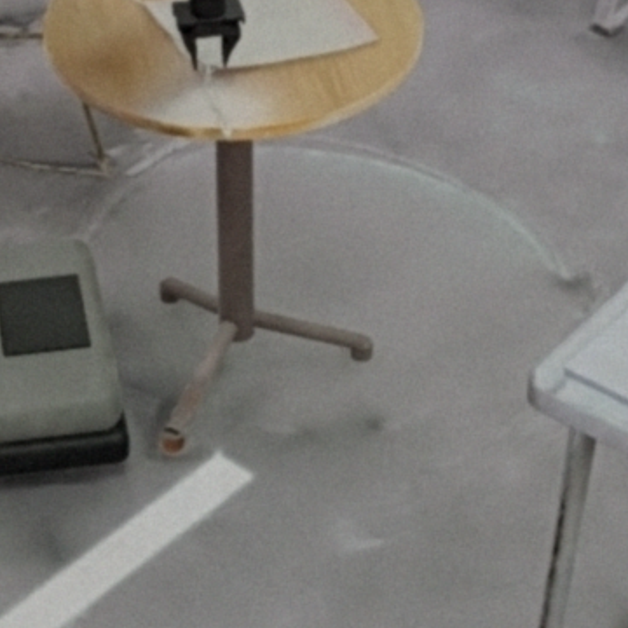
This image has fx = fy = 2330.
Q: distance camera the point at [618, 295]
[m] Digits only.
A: 3.11
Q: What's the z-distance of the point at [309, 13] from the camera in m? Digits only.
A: 3.75
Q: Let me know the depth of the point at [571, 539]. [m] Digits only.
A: 3.20
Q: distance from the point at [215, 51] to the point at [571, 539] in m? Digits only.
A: 0.99
